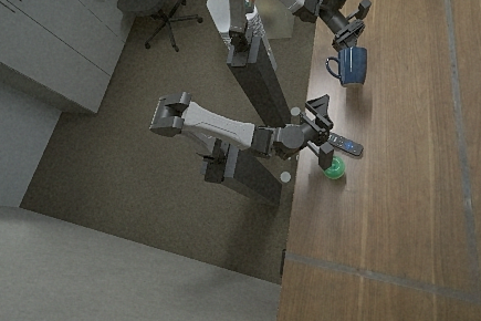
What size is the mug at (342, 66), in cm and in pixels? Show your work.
True size ≈ 11.3 cm
Endpoints: (326, 66), (366, 66)
Size in the image = 366 - 326 = 40 px
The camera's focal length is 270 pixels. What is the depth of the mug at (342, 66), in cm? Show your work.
Distance = focal length · true size / size in the image = 270 · 11.3 / 40 = 76.3 cm
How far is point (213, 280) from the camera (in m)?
1.339
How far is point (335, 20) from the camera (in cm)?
87.1
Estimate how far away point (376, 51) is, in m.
1.015
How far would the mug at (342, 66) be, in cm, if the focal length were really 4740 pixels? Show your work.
Distance = focal length · true size / size in the image = 4740 · 11.3 / 40 = 1339.0 cm
